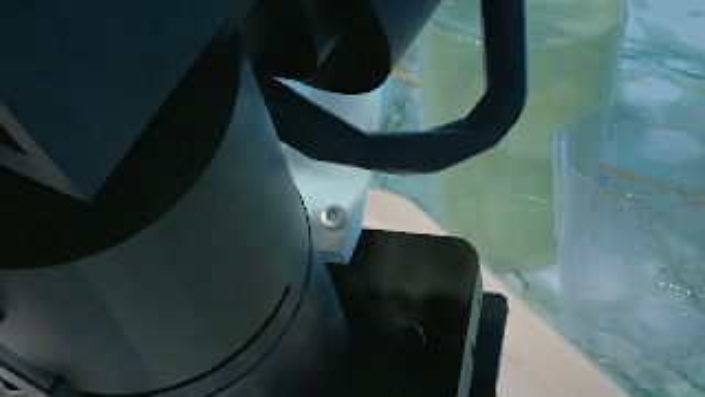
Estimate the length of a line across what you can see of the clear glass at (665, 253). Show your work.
Actual size ≈ 10.0 cm
Endpoints: (665, 99), (665, 385)
Size in the image = 385 − 99 = 286 px
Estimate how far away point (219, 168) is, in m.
0.216
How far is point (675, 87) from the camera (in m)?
0.738
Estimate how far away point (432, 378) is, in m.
0.308
